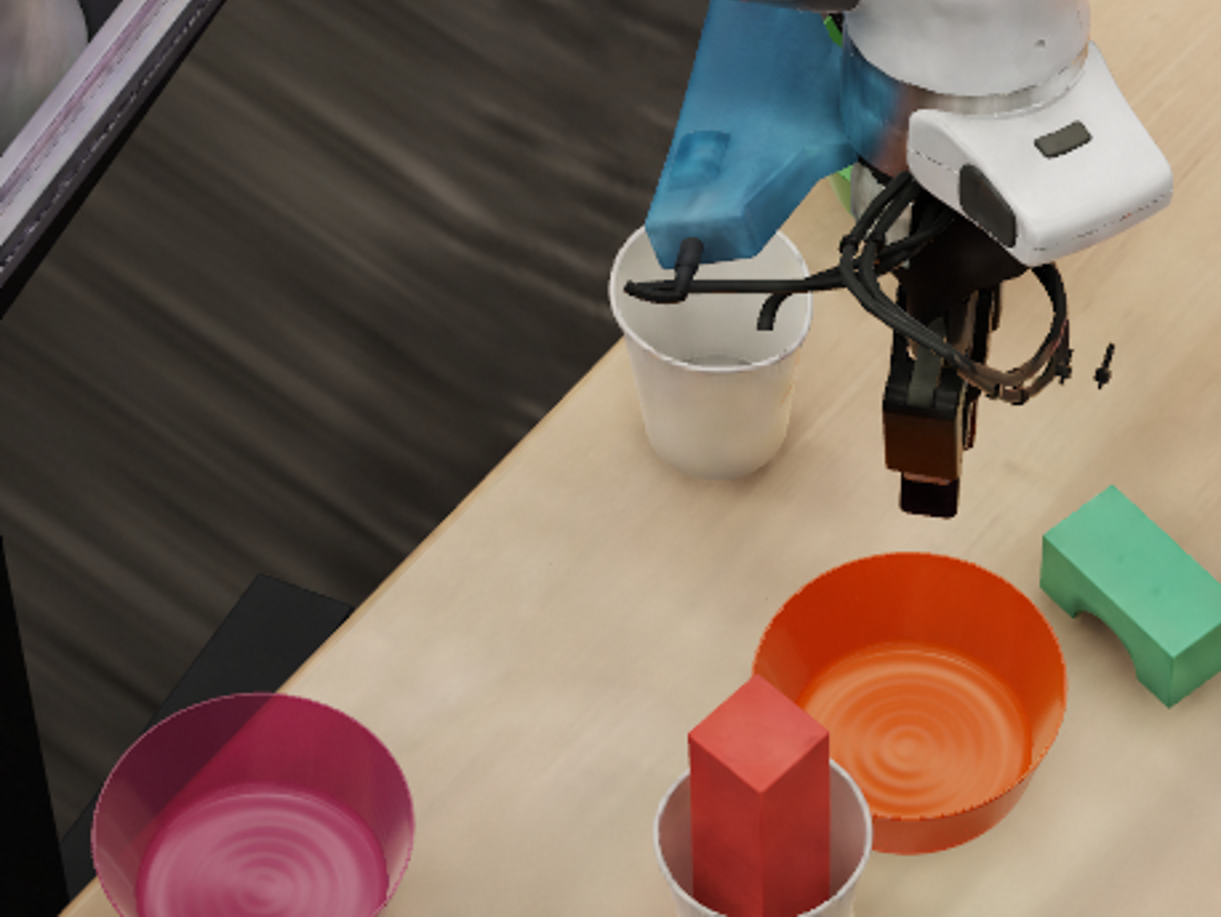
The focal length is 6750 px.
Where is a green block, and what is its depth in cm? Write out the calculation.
Location: (1115, 558)
Edge pixels: (1061, 521), (1220, 670)
Size in pixels = √((1220 - 1061)² + (670 - 521)²) = 218 px
Actual size ≈ 8.4 cm
Depth = focal length · actual size / size in pixels = 6750 · 8.4 / 218 = 260.1 cm
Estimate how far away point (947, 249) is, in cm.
241.6
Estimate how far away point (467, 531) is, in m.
2.63
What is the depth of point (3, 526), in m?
3.83
